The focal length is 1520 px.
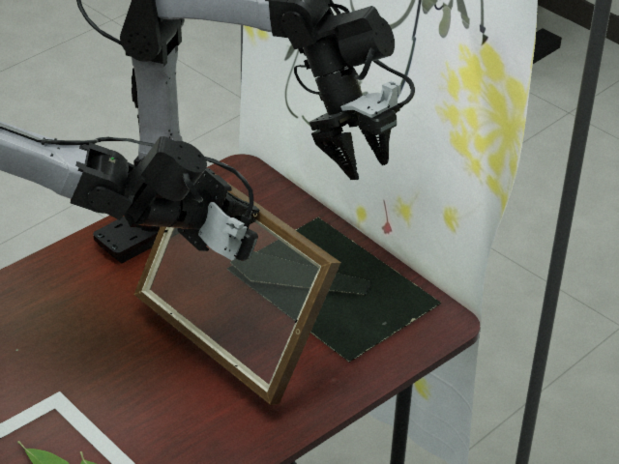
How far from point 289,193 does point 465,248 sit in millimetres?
392

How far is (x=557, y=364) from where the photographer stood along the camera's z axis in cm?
336.3

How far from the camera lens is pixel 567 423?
126.97 inches

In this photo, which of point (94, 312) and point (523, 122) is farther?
point (94, 312)

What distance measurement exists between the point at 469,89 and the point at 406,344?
407mm

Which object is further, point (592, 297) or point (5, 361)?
point (592, 297)

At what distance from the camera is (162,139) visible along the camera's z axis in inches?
78.94

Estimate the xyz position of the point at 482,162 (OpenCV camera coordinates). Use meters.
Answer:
(0.254, -0.102, 2.239)

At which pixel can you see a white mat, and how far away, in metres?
[75,418], 2.181 metres

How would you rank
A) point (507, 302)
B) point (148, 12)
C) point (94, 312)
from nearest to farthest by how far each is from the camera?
point (148, 12) < point (94, 312) < point (507, 302)

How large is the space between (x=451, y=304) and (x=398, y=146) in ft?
0.860

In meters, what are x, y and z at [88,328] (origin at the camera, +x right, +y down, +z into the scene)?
(-0.338, 0.147, 2.330)

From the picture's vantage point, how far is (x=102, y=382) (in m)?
2.241

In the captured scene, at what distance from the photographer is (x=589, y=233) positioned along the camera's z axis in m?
3.724

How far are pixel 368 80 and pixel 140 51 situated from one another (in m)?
0.381

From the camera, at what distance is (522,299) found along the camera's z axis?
3.529 m

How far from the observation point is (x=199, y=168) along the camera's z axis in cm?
200.5

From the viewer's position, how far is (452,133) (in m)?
2.276
